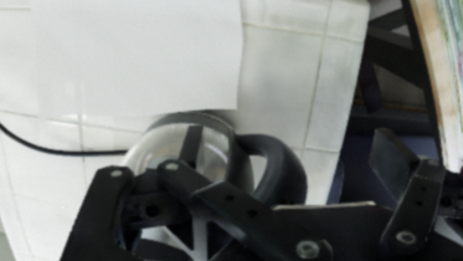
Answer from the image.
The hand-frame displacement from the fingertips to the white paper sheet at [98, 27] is 7.7 inches to the left, 1.4 inches up and 9.1 inches forward.
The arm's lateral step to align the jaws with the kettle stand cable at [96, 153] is 8.7 inches to the left.
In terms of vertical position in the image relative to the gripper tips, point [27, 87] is further up.
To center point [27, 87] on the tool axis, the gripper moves 12.7 inches to the left and 1.6 inches down.
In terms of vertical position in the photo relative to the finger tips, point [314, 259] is further down.
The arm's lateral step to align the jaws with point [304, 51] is 2.3 inches to the right.
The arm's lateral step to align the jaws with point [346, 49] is 4.4 inches to the right.
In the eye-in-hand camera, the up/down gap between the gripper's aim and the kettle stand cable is 5.3 inches down.
